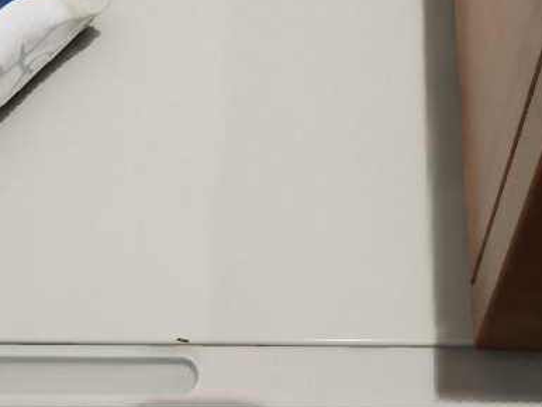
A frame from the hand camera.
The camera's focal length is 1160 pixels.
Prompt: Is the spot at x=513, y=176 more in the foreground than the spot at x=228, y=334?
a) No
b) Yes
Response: b

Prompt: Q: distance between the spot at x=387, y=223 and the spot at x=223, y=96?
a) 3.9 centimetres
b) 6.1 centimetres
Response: b

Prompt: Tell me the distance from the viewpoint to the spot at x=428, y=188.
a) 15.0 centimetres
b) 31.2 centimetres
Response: b

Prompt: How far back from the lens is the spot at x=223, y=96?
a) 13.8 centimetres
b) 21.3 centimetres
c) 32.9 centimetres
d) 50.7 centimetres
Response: c

